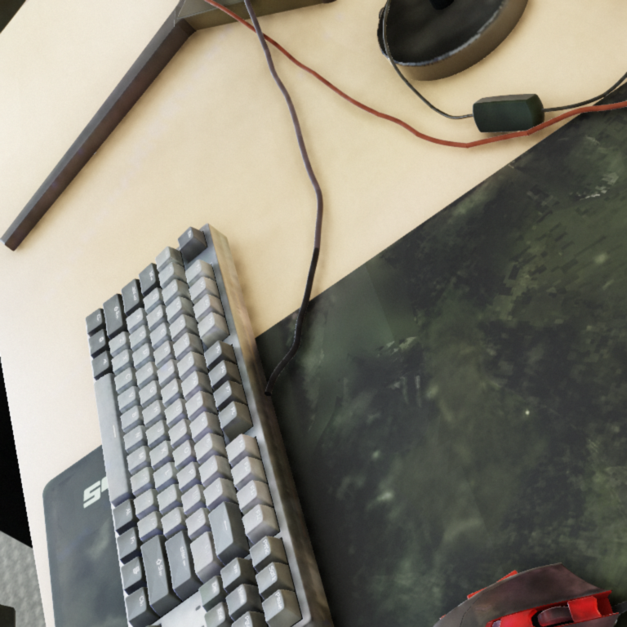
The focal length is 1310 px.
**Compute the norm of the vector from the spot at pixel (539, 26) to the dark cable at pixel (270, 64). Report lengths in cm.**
24.9 cm

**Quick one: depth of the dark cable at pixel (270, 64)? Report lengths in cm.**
107.8 cm

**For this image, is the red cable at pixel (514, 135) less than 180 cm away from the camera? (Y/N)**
Y

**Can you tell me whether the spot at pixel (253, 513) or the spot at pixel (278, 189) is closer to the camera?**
the spot at pixel (253, 513)

